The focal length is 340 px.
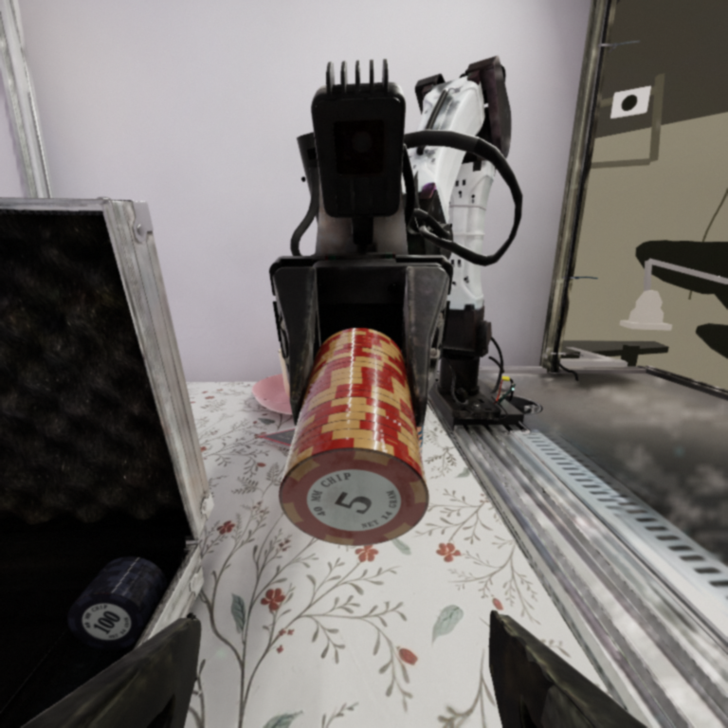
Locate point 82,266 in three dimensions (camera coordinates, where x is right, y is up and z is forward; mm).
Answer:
(-141, 49, 170)

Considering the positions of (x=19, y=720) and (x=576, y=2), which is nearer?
(x=19, y=720)

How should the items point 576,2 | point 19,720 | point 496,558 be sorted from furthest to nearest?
point 576,2
point 496,558
point 19,720

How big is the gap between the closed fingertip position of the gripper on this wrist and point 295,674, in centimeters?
15.1

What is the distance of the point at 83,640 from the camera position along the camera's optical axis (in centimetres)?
18.5

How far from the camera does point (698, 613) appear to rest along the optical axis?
0.213m

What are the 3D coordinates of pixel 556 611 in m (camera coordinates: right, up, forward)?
(0.123, -0.159, 0.216)

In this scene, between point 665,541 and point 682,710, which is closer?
point 682,710

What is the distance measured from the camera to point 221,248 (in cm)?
71.1

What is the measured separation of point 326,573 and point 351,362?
0.661 feet

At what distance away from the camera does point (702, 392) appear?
62.2 centimetres

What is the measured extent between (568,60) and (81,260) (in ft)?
2.857

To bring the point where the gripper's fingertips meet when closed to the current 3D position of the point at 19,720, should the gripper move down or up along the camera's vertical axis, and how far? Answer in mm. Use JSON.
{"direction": "down", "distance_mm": 95}

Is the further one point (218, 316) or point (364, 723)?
point (218, 316)

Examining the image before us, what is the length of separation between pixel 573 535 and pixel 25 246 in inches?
16.21

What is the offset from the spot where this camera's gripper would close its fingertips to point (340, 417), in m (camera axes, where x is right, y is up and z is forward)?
(-0.002, 0.050, 0.013)

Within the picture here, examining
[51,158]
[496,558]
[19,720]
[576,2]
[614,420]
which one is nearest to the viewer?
[19,720]

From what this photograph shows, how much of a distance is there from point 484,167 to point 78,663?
57.6 centimetres

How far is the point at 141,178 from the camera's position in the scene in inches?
26.67

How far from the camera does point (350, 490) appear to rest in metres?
0.087

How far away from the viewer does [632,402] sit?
57.2 cm

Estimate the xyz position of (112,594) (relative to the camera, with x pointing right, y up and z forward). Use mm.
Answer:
(-133, -122, 179)

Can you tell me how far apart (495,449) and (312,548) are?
0.850ft

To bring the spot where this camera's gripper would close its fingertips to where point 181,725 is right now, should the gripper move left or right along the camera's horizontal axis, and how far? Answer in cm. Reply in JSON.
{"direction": "left", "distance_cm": 3.3}

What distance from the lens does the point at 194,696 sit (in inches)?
6.77

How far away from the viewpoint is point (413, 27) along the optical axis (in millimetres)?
620

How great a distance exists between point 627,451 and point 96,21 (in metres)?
1.103
